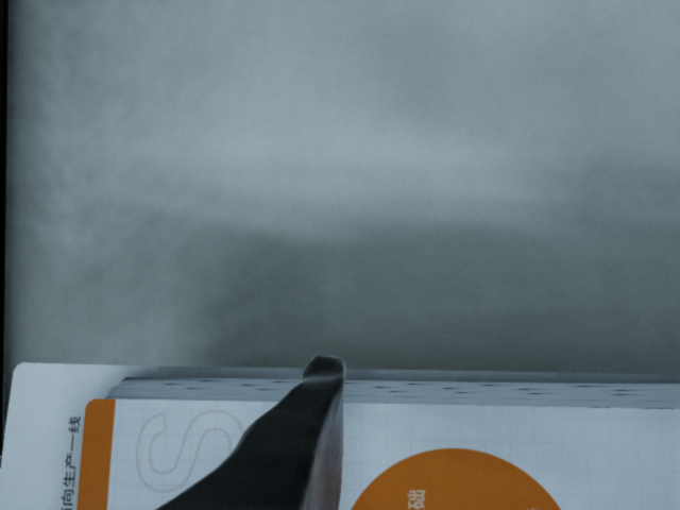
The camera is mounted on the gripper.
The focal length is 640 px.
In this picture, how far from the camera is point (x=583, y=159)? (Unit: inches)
8.9 inches

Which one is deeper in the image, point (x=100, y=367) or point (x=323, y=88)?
point (x=323, y=88)

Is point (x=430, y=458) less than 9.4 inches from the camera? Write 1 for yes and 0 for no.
1

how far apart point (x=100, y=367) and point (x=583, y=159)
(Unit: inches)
6.8 inches

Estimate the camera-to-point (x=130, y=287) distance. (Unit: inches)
8.8 inches

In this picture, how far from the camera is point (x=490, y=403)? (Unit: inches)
5.7 inches

